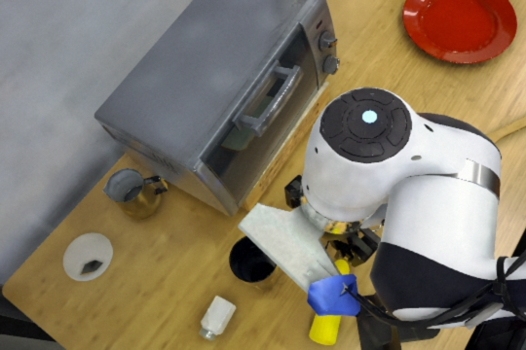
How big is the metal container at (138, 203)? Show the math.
Real size ≈ 10.7 cm
Edge pixels: (109, 178), (159, 205)
Size in pixels = √((159 - 109)² + (205 - 178)²) = 57 px
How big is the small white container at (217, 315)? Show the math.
Real size ≈ 5.7 cm
Edge pixels: (209, 331), (226, 300)
Size in pixels = √((226 - 209)² + (331 - 300)²) = 35 px
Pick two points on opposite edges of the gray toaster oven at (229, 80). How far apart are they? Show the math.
Real size ≈ 27.4 cm
Edge pixels: (163, 34), (294, 126)
Size in pixels = √((294 - 163)² + (126 - 34)²) = 160 px
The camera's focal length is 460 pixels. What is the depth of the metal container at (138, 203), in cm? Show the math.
Depth = focal length · real size / size in pixels = 460 · 10.7 / 57 = 86.4 cm
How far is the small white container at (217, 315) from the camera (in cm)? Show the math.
Depth = focal length · real size / size in pixels = 460 · 5.7 / 35 = 74.9 cm
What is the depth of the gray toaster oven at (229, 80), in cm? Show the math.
Depth = focal length · real size / size in pixels = 460 · 27.4 / 160 = 78.8 cm
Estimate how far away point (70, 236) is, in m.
0.883
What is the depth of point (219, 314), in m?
0.783
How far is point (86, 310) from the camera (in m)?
0.825
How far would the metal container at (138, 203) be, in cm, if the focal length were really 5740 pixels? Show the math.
Depth = focal length · real size / size in pixels = 5740 · 10.7 / 57 = 1077.5 cm
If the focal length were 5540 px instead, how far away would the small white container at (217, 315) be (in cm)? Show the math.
Depth = focal length · real size / size in pixels = 5540 · 5.7 / 35 = 902.2 cm
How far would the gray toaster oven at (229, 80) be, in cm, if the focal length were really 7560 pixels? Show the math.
Depth = focal length · real size / size in pixels = 7560 · 27.4 / 160 = 1294.7 cm
